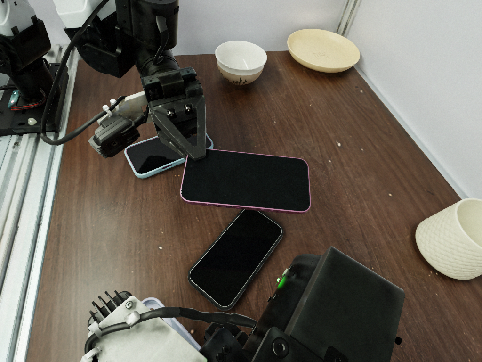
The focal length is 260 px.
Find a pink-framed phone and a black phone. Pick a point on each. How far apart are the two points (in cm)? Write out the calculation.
Pink-framed phone: pixel (283, 189), depth ~ 30.3 cm
Black phone: pixel (242, 235), depth ~ 40.1 cm
Difference in the image plane ~ 8.6 cm
Depth difference = 40.1 - 30.3 = 9.8 cm
Straight-line distance = sqrt(difference in the image plane**2 + depth difference**2) = sqrt(8.6**2 + 9.8**2) = 13.0 cm
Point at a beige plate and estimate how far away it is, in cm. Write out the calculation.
Pixel: (316, 46)
Opposite edges: (287, 42), (358, 59)
Apparent size = sqrt((358 - 287)**2 + (59 - 42)**2) = 73 px
True size ~ 19.8 cm
Depth = focal length * true size / apparent size = 260 * 19.8 / 73 = 70.5 cm
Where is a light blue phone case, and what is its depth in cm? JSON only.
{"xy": [147, 175], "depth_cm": 45.3}
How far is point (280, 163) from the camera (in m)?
0.319
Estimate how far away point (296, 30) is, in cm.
78.6
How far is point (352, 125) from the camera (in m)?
0.588
